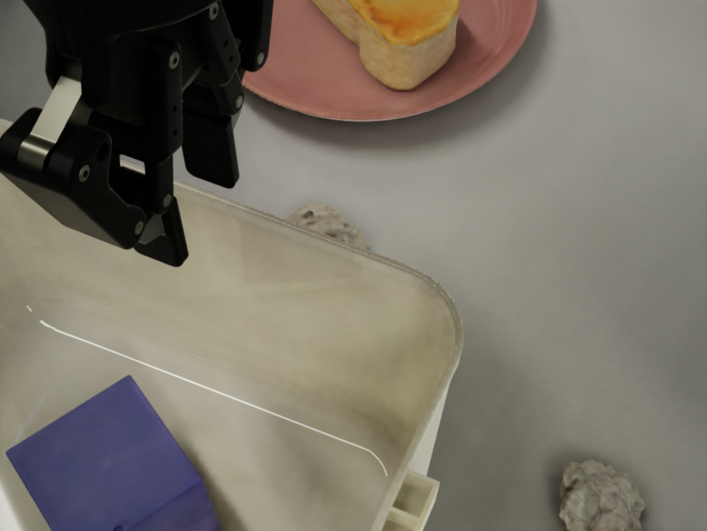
[request] The crumpled paper ball at (589,500) closer than 20 centimetres to the lens? True or false?
[reply] False
[request] Camera distance of point (549,380)? Measure in cm. Round it.
[reply] 53
[request] distance from camera to point (636,79)? Measure in cm. Round it.
[reply] 62
[request] what depth is point (600,42) at
Measure in cm. Round it.
[reply] 64
[request] How far away does point (608,220) sit from the point where this was shot? Measure in cm. Round it.
[reply] 57
[request] Which has more distance from the camera: point (340,335) or point (634,93)?
[reply] point (634,93)
